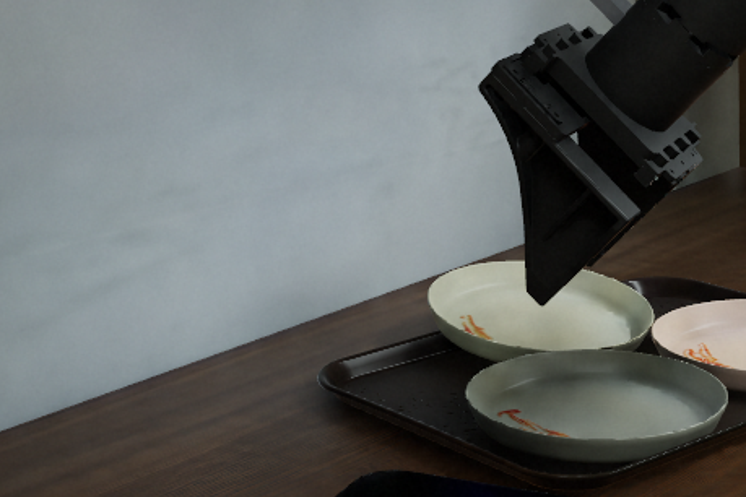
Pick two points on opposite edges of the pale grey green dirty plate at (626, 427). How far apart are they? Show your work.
True size: about 18.1 cm
Opposite edges: (470, 406), (726, 406)
Size in pixels = 726 - 470 = 256 px
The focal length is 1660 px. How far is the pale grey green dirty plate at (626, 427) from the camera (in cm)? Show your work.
Depth = focal length * true size / size in pixels = 1660 * 18.1 / 256 = 117.4 cm
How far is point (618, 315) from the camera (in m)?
1.393
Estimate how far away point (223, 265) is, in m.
1.350
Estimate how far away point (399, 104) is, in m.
1.501
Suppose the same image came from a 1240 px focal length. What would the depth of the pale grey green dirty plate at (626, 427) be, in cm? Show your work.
Depth = focal length * true size / size in pixels = 1240 * 18.1 / 256 = 87.7 cm
